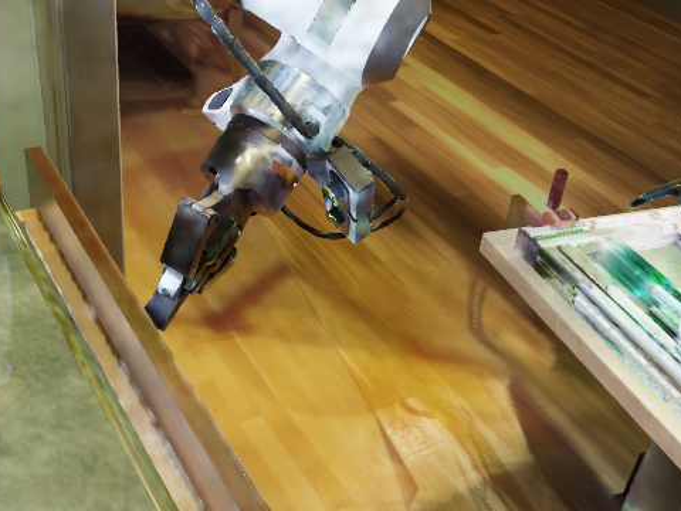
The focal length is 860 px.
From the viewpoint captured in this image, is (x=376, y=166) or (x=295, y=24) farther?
(x=376, y=166)

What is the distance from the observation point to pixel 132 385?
63.3 centimetres

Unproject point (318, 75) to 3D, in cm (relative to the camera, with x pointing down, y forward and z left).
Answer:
(-14.2, 68.5, 1.8)

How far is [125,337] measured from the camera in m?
0.639

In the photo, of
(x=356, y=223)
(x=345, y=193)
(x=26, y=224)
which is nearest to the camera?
(x=345, y=193)

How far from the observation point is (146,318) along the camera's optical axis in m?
0.630

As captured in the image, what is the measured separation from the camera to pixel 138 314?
0.633 metres

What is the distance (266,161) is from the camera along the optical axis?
0.674 meters

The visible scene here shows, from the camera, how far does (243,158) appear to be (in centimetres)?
67.1

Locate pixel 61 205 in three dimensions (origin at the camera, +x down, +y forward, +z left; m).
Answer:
(-0.043, 0.741, 0.241)

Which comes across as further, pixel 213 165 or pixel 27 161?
pixel 27 161

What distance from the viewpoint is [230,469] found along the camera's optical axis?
0.523 m

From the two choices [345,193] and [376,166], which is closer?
[345,193]

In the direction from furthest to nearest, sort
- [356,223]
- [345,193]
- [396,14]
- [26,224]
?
[26,224], [356,223], [345,193], [396,14]

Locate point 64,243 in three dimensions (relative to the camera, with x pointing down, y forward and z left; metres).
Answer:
(-0.011, 0.751, 0.241)

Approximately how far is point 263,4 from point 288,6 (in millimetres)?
22

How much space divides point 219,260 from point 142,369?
11.6cm

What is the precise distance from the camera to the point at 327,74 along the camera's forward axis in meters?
0.685

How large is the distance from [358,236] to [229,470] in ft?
0.917

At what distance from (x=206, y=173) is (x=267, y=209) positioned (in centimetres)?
5.8

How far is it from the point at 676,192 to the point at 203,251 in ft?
1.657

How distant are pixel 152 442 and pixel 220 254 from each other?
0.549ft

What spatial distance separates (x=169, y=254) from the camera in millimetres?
653
